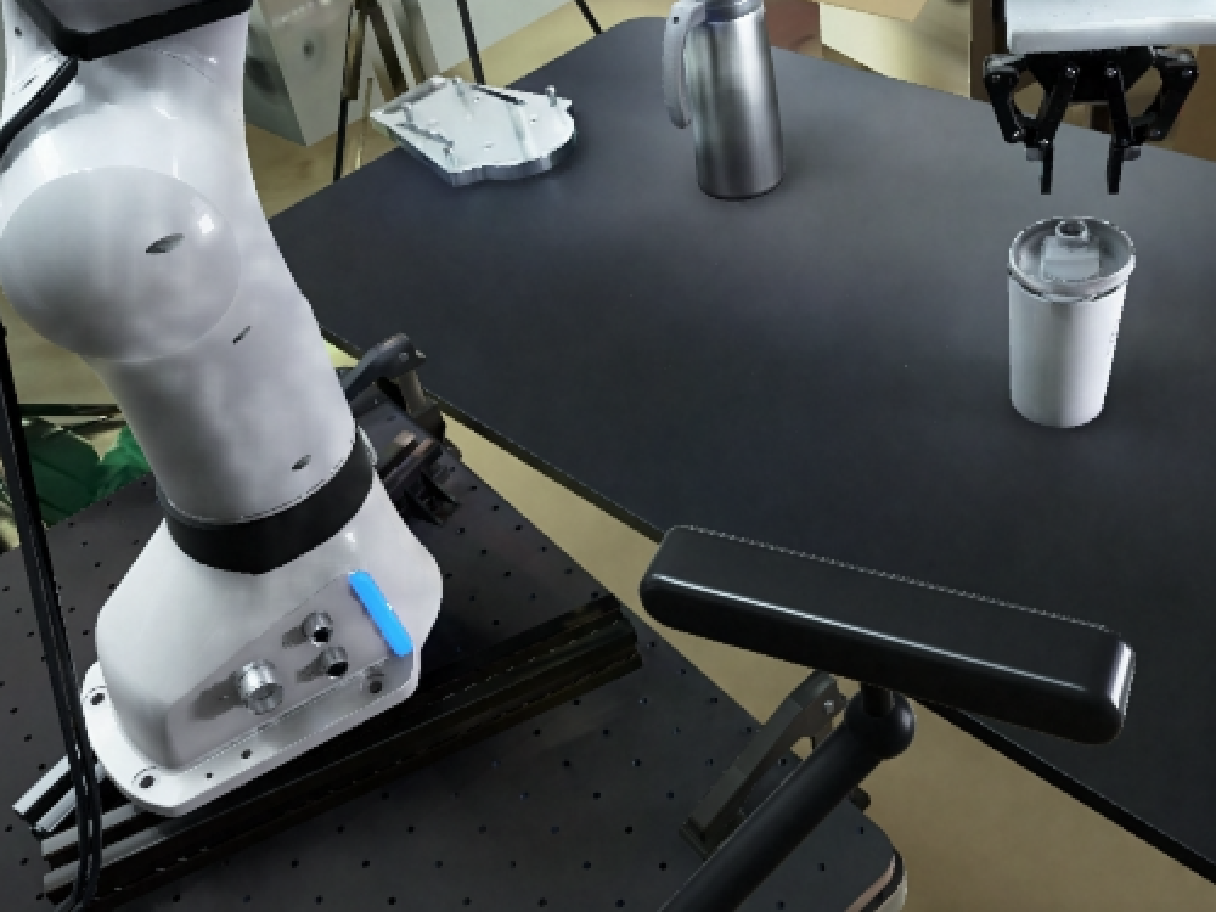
the cup lid near [1088, 266] grasp width (mm)	86
farther from viewpoint the cup lid near [1088, 266] vs the silver cup near [740, 127]	silver cup
